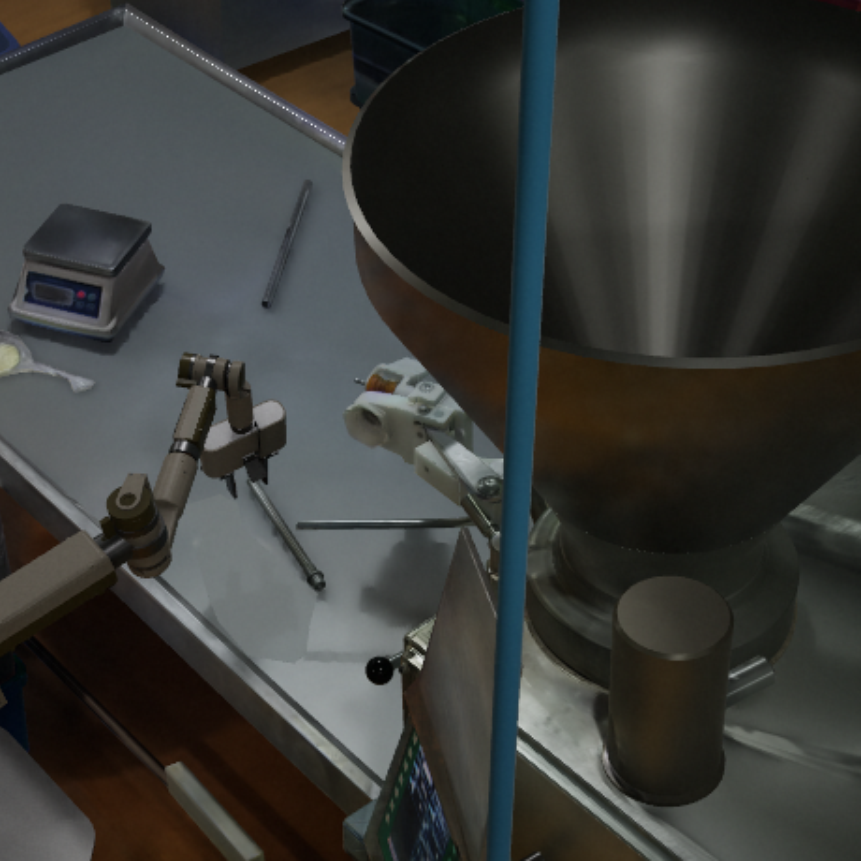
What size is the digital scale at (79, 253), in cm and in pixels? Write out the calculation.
Actual span ≈ 26.1 cm
Opposite edges: (24, 256), (153, 288)
Span in pixels = sqrt((153 - 24)^2 + (288 - 256)^2) = 133 px
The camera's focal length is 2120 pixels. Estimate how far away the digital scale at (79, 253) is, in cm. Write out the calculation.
Depth = focal length * actual span / span in pixels = 2120 * 26.1 / 133 = 416.0 cm
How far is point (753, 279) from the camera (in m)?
2.765
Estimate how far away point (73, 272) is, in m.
4.070
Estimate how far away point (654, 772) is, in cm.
258.6
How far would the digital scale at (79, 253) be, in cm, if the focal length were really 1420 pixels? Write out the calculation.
Depth = focal length * actual span / span in pixels = 1420 * 26.1 / 133 = 278.7 cm
